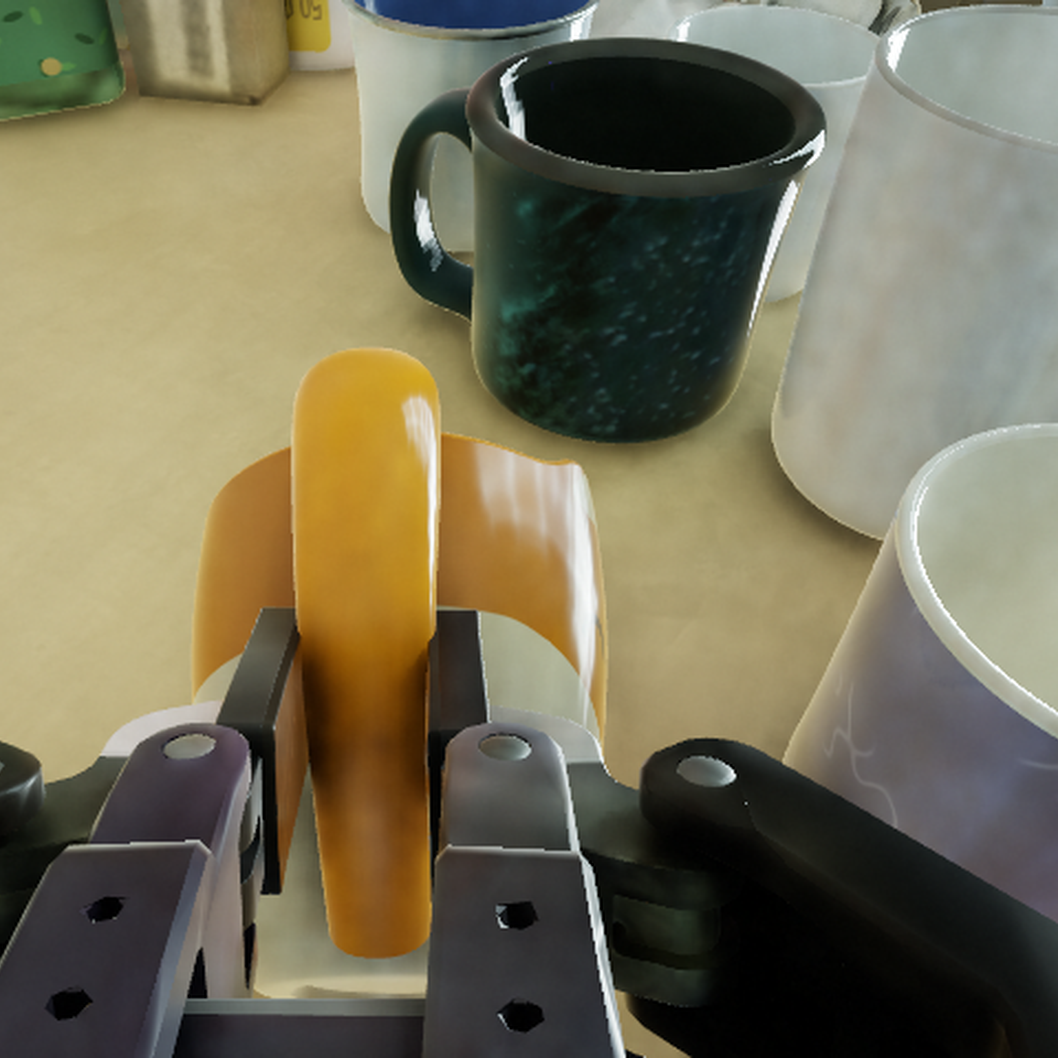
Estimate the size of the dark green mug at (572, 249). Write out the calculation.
Actual size ≈ 12.8 cm
Edges: (515, 413), (648, 37)
Size in the image = √((648 - 515)² + (413 - 37)²) = 399 px
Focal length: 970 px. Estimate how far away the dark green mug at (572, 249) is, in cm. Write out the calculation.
Distance = focal length · actual size / size in the image = 970 · 12.8 / 399 = 31.1 cm
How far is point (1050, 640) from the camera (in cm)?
21.1
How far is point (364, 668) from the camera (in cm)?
12.6
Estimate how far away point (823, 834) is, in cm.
8.2
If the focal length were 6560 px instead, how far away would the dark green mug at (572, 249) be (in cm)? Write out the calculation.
Distance = focal length · actual size / size in the image = 6560 · 12.8 / 399 = 210.4 cm
